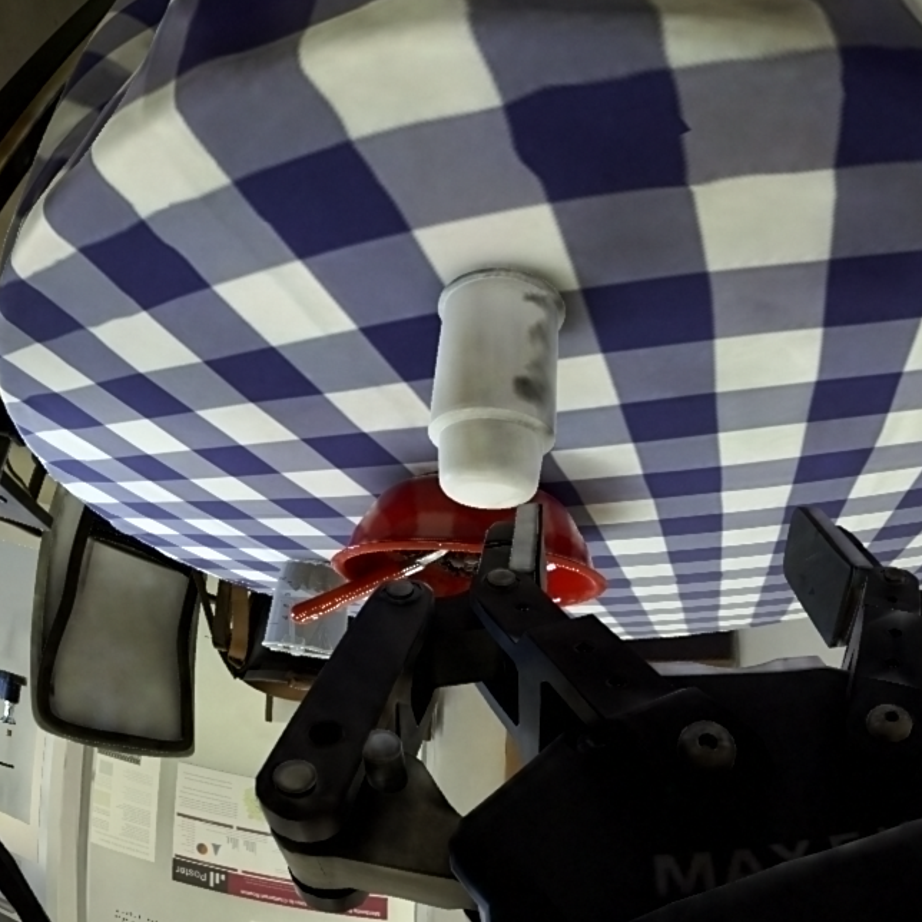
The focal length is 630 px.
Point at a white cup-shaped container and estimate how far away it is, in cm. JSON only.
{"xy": [508, 347], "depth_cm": 19.0}
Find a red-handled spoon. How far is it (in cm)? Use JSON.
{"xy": [361, 584], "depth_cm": 36.9}
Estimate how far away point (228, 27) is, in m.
0.14
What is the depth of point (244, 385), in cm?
27.6
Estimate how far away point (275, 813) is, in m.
0.06
